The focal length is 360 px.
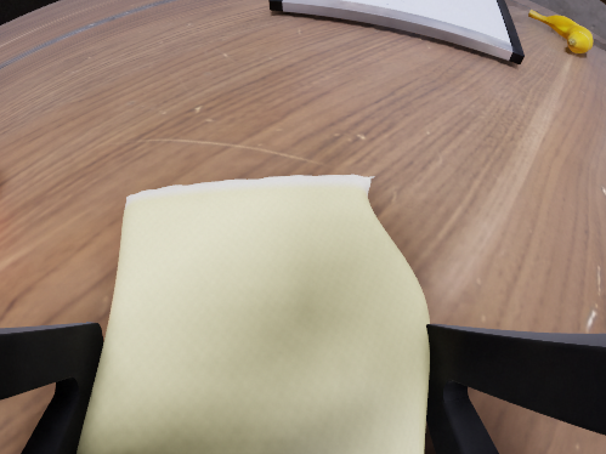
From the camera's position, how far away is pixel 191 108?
0.502ft

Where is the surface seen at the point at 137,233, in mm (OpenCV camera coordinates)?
(-41, 2, 82)

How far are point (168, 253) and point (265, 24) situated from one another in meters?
0.23

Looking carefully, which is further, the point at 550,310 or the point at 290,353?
the point at 550,310

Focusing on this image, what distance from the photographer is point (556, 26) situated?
407 mm

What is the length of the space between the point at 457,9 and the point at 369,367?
0.31 metres

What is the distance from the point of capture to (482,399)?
7.7 centimetres

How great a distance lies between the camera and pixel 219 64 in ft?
0.61

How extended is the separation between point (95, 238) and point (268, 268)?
6.3 cm

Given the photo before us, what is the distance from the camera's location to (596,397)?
2.7 centimetres

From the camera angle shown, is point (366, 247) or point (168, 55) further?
point (168, 55)

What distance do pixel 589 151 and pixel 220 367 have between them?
231 mm

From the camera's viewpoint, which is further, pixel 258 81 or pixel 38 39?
pixel 38 39

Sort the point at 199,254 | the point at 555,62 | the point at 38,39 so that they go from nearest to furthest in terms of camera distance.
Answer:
the point at 199,254 → the point at 38,39 → the point at 555,62

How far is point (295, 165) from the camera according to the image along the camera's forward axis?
0.13m

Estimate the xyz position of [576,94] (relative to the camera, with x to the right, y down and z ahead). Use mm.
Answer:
(237, -114, 233)

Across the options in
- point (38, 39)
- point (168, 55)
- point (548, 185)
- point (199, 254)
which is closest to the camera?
point (199, 254)

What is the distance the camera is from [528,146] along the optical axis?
0.16 meters

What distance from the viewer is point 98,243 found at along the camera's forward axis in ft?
0.33

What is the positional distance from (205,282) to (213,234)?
1.4 centimetres

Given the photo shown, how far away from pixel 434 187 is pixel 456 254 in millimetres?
31

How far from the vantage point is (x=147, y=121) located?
5.70 inches

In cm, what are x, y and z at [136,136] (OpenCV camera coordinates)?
(-7.0, -3.9, 13.7)
